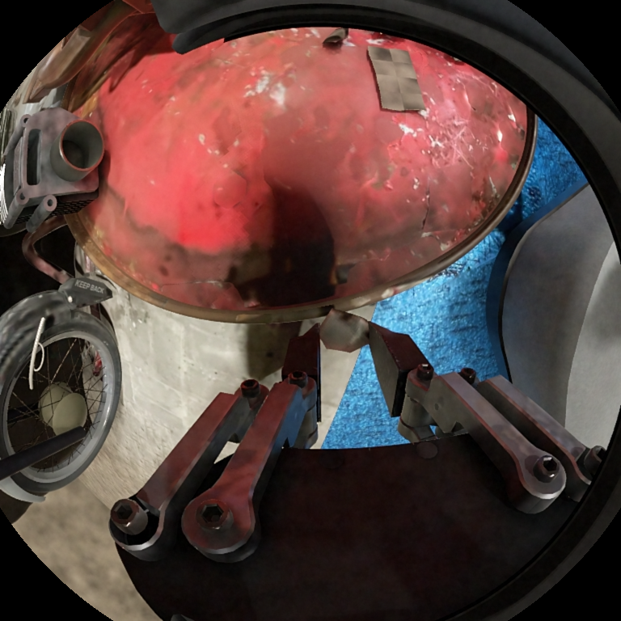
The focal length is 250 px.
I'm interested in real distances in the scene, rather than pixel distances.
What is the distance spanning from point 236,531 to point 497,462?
0.150 ft

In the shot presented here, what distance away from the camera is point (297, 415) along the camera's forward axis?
56mm

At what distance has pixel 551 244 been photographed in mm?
214

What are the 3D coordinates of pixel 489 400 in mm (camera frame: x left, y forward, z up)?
(-44, 49, -22)

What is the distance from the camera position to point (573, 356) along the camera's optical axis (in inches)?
6.61

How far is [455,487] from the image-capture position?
0.105ft

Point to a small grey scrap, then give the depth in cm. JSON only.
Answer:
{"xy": [340, 327], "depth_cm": 12.3}

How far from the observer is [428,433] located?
65 mm

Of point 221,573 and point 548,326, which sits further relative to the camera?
point 548,326

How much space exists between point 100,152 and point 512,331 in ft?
1.77

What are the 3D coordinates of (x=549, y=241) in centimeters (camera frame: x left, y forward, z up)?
(-31.6, 22.0, 9.1)

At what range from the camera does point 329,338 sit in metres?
0.13

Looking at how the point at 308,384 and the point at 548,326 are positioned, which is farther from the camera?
the point at 548,326

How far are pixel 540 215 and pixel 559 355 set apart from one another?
0.24m

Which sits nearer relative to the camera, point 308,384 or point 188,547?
point 188,547

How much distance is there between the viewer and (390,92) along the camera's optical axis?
135 mm

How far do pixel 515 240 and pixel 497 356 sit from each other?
0.20 metres

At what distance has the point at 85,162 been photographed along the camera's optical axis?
0.15 meters

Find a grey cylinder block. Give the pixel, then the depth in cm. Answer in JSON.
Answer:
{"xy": [50, 192], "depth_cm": 11.8}
